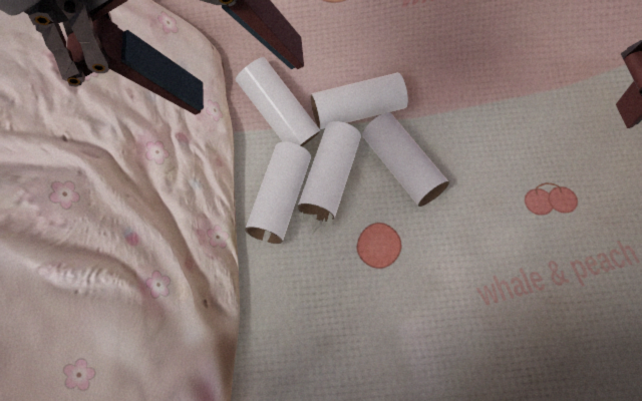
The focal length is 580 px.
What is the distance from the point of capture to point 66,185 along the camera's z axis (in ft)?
1.565

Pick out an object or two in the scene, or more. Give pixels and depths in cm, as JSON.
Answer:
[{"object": "white paper tube", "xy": [388, 131], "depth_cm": 62.2}]

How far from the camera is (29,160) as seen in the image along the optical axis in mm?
474

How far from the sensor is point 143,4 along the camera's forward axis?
570 millimetres

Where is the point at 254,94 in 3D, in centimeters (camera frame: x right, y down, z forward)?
(-7.2, -11.4, 62.6)

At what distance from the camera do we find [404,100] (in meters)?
0.643

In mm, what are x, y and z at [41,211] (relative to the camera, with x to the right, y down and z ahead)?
(-222, 8, 463)

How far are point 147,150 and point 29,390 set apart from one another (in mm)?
234

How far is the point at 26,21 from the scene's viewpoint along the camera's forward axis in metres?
0.498

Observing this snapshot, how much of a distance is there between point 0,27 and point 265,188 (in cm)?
27.4

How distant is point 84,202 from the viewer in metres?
0.486

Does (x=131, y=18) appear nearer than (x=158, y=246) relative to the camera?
No

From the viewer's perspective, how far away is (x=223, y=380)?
52.8cm

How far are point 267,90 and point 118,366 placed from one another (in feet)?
1.021

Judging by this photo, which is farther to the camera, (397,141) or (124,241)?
(397,141)

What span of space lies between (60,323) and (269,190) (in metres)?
0.231

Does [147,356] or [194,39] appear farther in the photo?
[194,39]

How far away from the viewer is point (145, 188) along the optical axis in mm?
548
